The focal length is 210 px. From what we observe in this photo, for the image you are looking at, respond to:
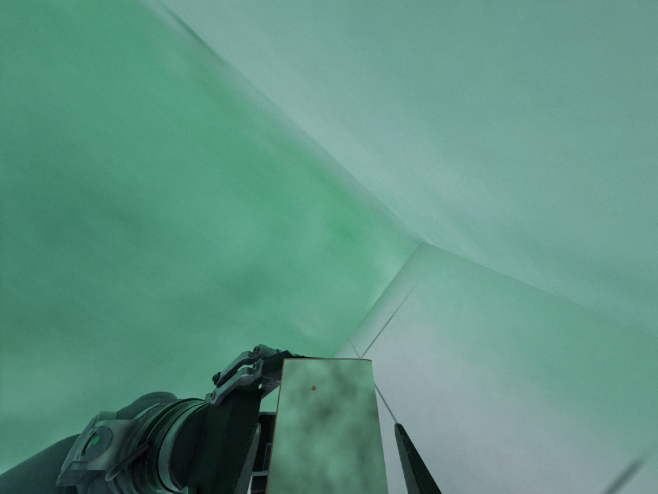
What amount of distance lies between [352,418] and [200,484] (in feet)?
0.382

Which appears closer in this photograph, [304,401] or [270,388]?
[304,401]

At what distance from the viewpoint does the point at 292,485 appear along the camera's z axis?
0.292 feet

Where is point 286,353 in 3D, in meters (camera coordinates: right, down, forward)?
(-0.029, 0.073, 0.145)

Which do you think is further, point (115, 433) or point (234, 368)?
point (115, 433)

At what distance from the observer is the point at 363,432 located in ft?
0.330

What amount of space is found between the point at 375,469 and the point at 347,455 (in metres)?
0.013

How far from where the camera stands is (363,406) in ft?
0.353

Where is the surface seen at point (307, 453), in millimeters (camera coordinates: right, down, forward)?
(-10, 93, 96)

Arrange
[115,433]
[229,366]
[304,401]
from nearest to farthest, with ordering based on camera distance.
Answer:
[304,401] < [229,366] < [115,433]

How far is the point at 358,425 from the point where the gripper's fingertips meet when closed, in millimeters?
15

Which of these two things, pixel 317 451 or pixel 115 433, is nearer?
pixel 317 451

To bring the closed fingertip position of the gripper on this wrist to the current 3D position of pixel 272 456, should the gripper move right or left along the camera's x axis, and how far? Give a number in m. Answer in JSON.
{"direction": "left", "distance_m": 0.025}

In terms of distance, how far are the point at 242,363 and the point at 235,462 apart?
0.306 feet

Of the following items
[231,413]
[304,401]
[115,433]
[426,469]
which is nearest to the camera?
[426,469]

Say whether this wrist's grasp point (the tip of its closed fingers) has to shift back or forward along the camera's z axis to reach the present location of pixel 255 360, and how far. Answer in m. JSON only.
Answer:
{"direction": "forward", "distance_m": 0.068}

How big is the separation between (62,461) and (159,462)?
0.209 m

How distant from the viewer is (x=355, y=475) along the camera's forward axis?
0.091 meters

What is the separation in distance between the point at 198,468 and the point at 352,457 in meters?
0.122

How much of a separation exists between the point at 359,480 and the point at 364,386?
1.35 inches

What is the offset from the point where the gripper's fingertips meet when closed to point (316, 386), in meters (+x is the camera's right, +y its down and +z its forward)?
(-0.006, -0.008, 0.013)

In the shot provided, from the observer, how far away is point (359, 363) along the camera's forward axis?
0.398 ft

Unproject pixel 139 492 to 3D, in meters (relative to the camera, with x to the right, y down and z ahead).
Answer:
(-0.147, 0.190, 0.164)

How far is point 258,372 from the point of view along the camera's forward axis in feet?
0.502

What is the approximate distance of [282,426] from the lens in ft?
0.336

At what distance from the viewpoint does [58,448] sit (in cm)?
24.8

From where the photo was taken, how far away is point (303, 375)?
117 mm
